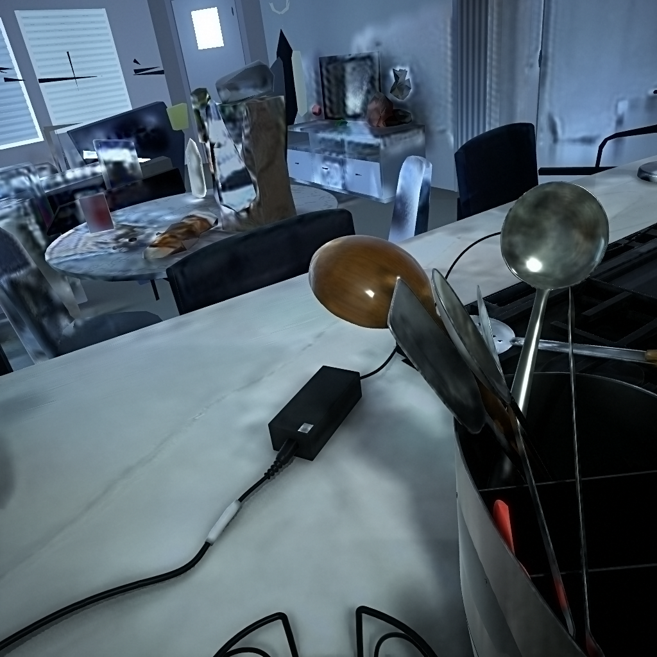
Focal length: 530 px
| the metal skimmer at (631, 357) depth from viewpoint (m) | 0.514 |
| the metal utensil at (454, 308) z distance from camera (m) | 0.288 |
| range to the black power adapter at (308, 409) (m) | 0.509 |
| the silver ladle at (548, 258) vs the cast iron grate at (601, 308) closest | silver ladle |
| depth at pixel (192, 339) (m) | 0.741 |
